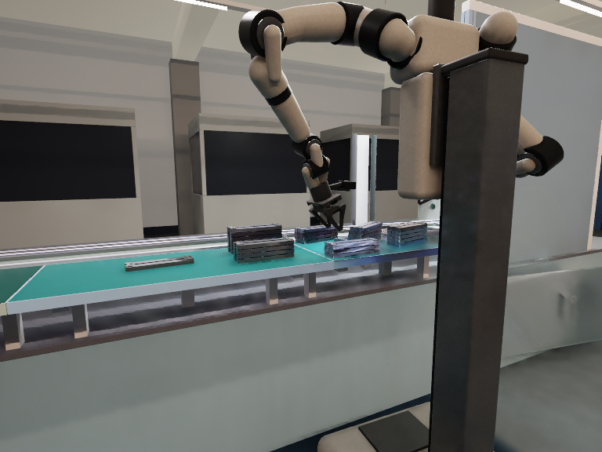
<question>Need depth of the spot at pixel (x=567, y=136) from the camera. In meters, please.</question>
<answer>1.8 metres</answer>
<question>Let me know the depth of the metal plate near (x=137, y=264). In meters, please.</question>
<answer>0.9 metres</answer>
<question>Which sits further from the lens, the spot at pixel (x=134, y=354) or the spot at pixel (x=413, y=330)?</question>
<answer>the spot at pixel (x=413, y=330)</answer>
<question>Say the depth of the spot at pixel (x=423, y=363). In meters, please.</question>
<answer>1.5 metres</answer>
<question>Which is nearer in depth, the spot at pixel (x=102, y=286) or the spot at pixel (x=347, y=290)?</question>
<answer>the spot at pixel (x=102, y=286)</answer>
